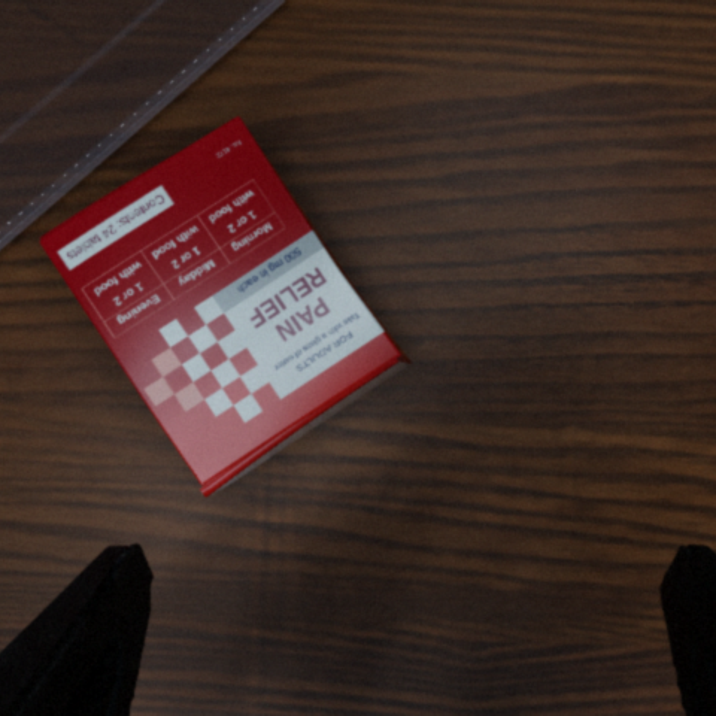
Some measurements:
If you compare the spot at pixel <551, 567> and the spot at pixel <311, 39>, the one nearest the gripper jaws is the spot at pixel <551, 567>.
